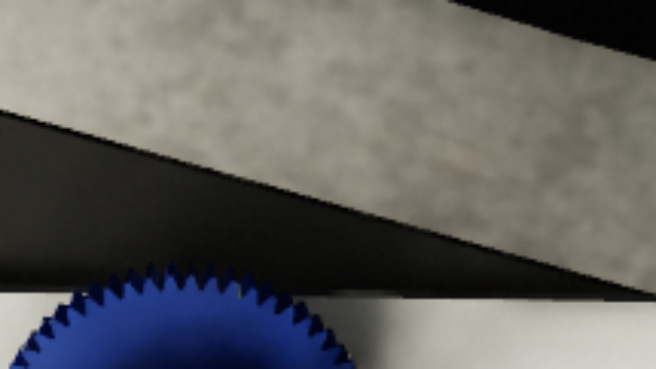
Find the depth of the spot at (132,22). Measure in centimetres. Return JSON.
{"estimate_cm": 111.4}
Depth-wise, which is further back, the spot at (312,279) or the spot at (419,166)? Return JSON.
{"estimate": "spot at (419,166)"}
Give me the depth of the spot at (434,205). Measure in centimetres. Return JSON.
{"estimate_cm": 117.6}
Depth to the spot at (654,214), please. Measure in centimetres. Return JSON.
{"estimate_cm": 120.5}
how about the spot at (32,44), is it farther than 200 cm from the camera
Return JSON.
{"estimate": false}
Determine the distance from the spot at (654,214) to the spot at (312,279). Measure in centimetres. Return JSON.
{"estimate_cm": 106.1}
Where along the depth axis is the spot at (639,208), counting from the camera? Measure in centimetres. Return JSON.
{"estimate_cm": 120.2}
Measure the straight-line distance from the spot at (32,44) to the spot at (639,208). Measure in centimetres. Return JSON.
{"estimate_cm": 65.9}
